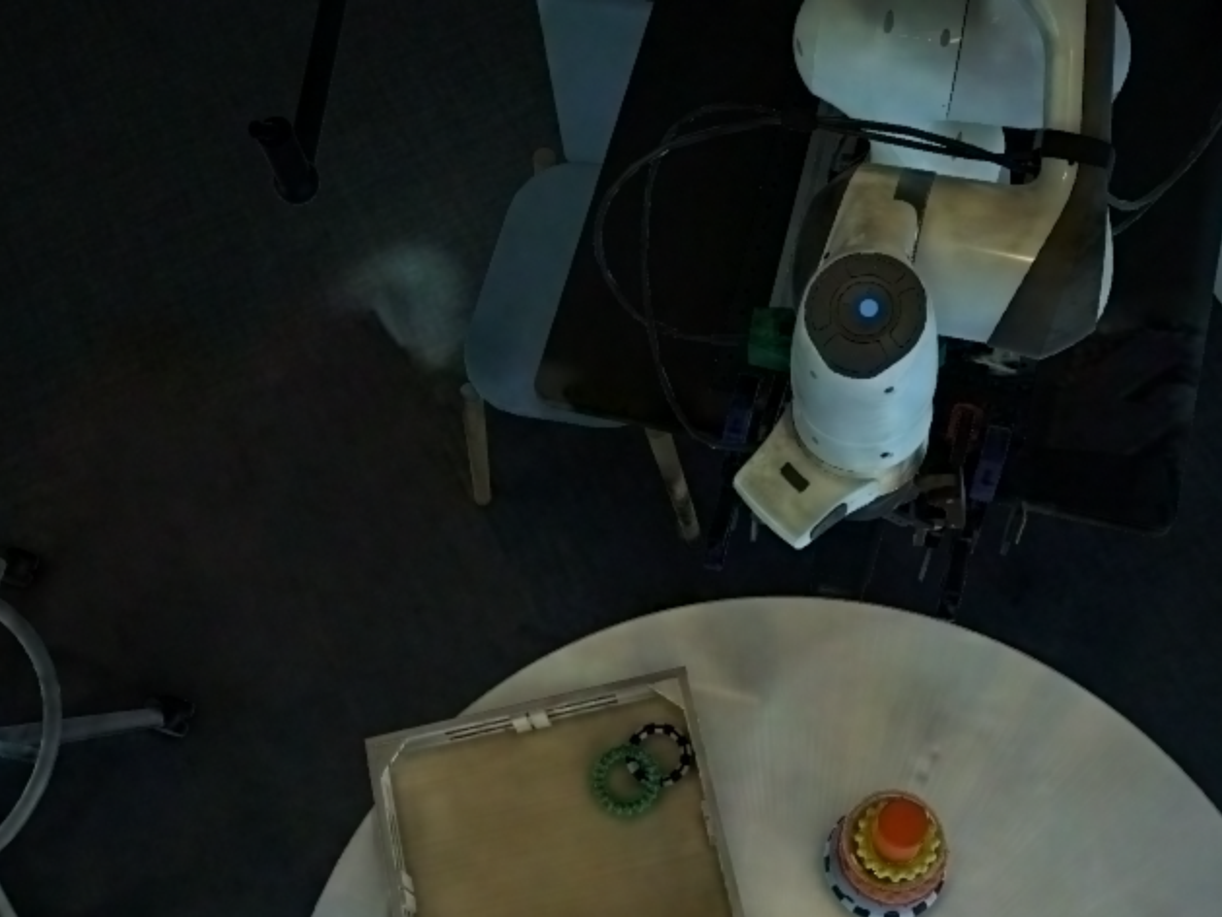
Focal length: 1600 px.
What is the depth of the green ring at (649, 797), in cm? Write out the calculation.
Real span ≈ 6.2 cm
Opposite edges: (625, 746), (625, 814)
Span in pixels = 814 − 746 = 68 px
Distance = focal length × real span / span in pixels = 1600 × 6.2 / 68 = 145.9 cm
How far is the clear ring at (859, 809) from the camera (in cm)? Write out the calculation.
Real span ≈ 8.3 cm
Opposite edges: (857, 802), (930, 876)
Span in pixels = √((930 − 857)² + (876 − 802)²) = 104 px
Distance = focal length × real span / span in pixels = 1600 × 8.3 / 104 = 127.7 cm
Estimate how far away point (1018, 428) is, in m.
1.53
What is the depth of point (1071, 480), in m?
1.52
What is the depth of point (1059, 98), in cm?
92.6
